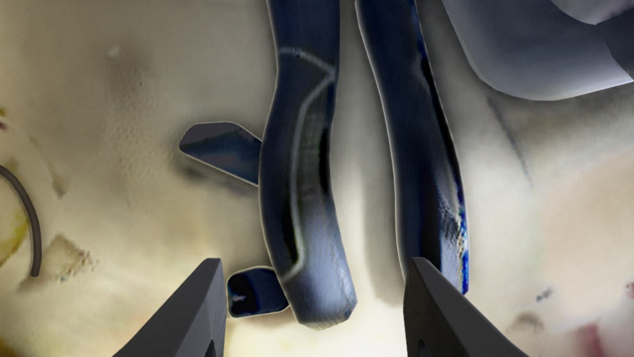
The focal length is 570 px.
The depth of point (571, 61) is 13.5 cm.
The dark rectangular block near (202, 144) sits 18.1 cm from the camera.
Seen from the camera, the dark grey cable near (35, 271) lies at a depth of 18.4 cm.
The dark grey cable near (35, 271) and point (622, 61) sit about 17.5 cm from each other.
